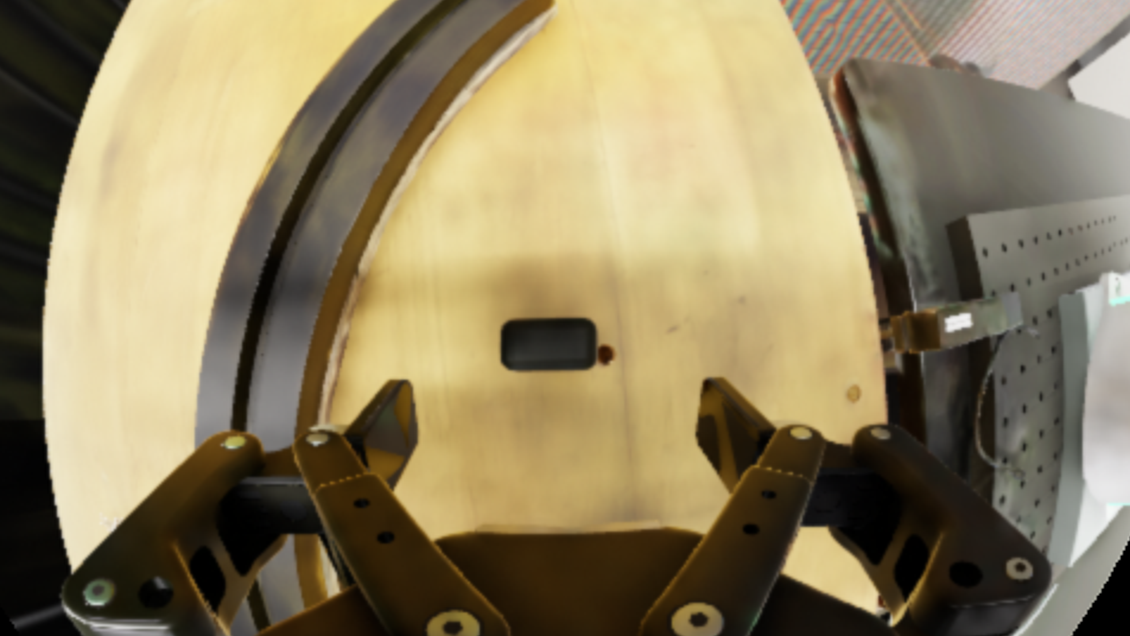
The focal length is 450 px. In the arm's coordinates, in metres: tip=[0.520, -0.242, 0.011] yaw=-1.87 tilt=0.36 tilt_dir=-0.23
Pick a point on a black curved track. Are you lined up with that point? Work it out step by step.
Black curved track: pixel (314, 293)
Going straight down, the gripper lands at: (556, 383)
Offset right in the image ≈ -0.101 m
Offset up in the image ≈ 0.035 m
Image right, in the arm's axes = (cos(yaw), sin(yaw)) = (cos(-1.87), sin(-1.87)) = (-0.295, -0.956)
Image up, in the arm's axes = (-sin(yaw), cos(yaw)) = (0.956, -0.295)
Move = offset right × image right + offset up × image up = -0.101 × (-0.295, -0.956) + 0.035 × (0.956, -0.295) = (0.063, 0.086) m
Target = tip + move = (0.520, -0.242) + (0.063, 0.086) = (0.583, -0.156) m
Length of the move = √(0.063² + 0.086²) = 0.107 m
Lined up (within 0.02 m)? 0.107 ≥ 0.02, so no
